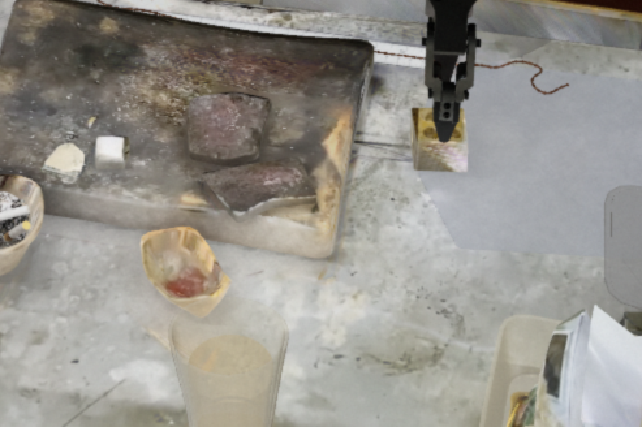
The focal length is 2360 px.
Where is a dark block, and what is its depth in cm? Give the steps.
Position in the image: (279, 184)
Edge pixels: (216, 198), (309, 180)
Size in pixels = √((309 - 216)² + (198 - 180)²) = 95 px
Actual size ≈ 7.4 cm
Distance = focal length × actual size / size in pixels = 2360 × 7.4 / 95 = 183.8 cm
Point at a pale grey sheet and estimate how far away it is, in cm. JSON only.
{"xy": [498, 201], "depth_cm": 186.1}
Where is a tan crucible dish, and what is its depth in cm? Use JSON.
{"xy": [189, 261], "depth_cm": 180.3}
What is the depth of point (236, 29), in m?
1.974
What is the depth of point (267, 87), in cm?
191.7
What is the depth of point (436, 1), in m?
1.752
